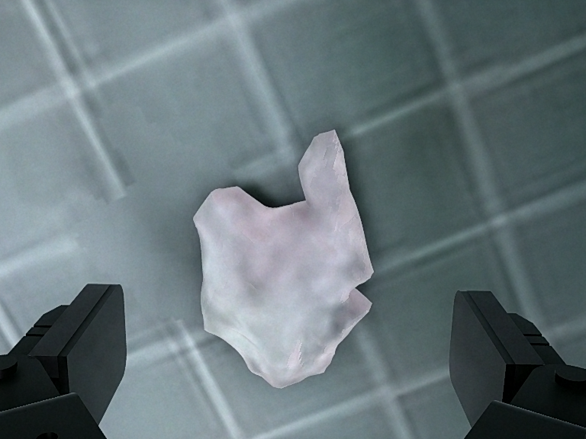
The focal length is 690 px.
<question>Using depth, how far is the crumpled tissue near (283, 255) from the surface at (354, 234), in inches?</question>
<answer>About 0.7 in.</answer>
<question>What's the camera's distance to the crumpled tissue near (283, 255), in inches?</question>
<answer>About 6.8 in.</answer>
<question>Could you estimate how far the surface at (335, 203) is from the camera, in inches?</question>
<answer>About 6.6 in.</answer>
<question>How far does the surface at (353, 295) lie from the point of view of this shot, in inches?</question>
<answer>About 7.2 in.</answer>
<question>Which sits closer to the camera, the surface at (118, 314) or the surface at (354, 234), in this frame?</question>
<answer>The surface at (118, 314).</answer>
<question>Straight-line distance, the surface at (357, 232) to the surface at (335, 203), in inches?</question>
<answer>About 0.5 in.</answer>
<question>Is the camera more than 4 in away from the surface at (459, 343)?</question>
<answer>Yes.</answer>
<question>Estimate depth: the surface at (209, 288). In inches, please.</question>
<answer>About 6.9 in.</answer>
